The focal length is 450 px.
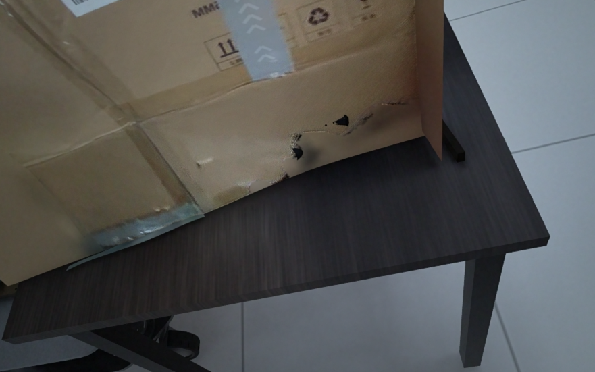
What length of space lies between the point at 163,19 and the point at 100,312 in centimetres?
41.7

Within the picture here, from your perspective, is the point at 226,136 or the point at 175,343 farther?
the point at 175,343

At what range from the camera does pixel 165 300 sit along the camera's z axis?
2.014ft

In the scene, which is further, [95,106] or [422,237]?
[422,237]

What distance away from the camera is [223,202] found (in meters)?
0.675

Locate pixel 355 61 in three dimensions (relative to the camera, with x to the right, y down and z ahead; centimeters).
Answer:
(6.9, -14.8, 53.9)

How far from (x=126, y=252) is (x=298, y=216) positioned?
0.882 feet

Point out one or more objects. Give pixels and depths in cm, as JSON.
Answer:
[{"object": "cardboard", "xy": [432, 121], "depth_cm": 58.2}]

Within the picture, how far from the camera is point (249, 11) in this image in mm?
450

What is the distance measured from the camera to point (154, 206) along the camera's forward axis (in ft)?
2.143

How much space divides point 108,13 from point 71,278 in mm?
434

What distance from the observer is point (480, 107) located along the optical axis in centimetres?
65.3

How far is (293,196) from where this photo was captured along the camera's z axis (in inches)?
25.72

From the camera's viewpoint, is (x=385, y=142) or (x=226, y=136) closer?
(x=226, y=136)

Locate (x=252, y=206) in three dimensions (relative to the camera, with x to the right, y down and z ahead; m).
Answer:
(-0.065, 0.031, 0.663)

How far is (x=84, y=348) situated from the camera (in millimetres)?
999

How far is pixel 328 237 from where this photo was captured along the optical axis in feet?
1.969

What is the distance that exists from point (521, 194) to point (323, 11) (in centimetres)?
32.9
